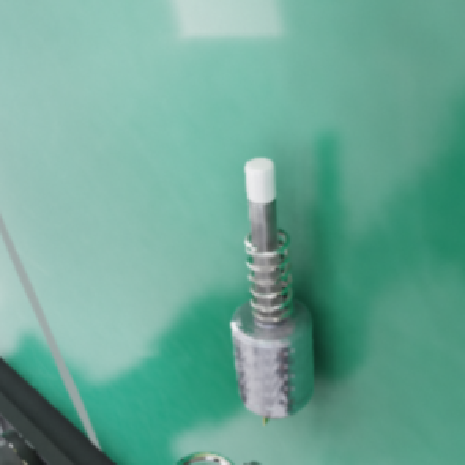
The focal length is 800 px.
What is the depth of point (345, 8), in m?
0.172
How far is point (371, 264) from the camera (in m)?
0.207
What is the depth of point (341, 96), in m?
0.186
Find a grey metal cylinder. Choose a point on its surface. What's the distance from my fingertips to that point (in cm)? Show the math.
Where the fingertips would meet: pixel (206, 457), depth ≈ 14.0 cm
Grey metal cylinder: pixel (267, 361), depth ≈ 22.9 cm
Forward = object depth - fingertip depth = 22.9 - 14.0 = 8.9 cm
Right of the fingertips ≈ 1.1 cm
Down from the fingertips ≈ -1.2 cm
Straight-line distance = √(forward² + right² + down²) = √(8.9² + 1.1² + (-1.2)²) = 9.0 cm
